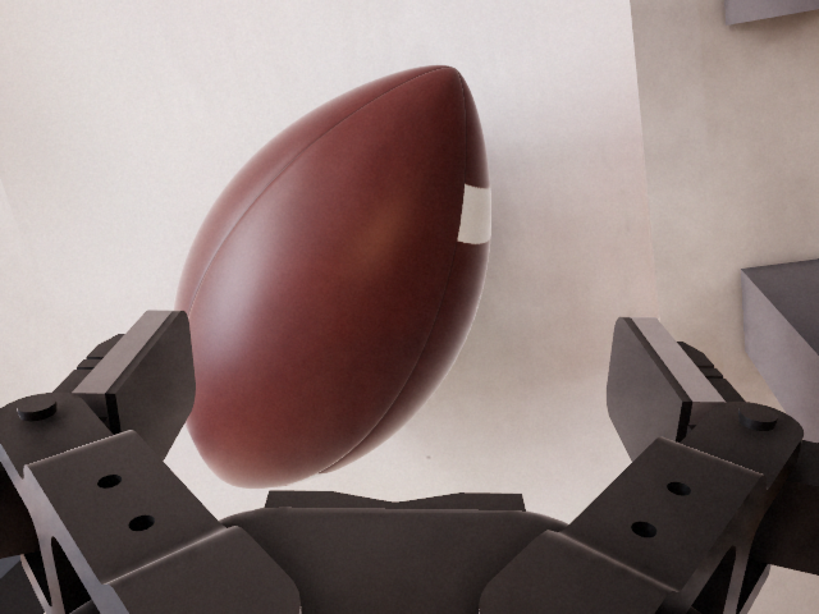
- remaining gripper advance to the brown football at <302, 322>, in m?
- 0.145 m
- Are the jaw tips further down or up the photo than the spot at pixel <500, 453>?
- up
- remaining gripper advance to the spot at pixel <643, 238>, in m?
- 0.264 m
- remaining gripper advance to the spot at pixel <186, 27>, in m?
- 0.317 m
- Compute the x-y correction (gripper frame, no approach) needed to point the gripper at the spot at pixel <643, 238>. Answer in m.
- right 0.136 m, down 0.054 m
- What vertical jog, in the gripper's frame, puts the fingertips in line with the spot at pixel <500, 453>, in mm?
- down 203 mm
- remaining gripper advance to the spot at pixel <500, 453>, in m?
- 0.271 m
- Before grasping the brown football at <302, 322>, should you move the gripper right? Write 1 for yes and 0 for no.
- 0
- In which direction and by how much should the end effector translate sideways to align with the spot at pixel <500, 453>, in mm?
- right 62 mm
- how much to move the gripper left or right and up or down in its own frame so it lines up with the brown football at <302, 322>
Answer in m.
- left 0.044 m, down 0.057 m
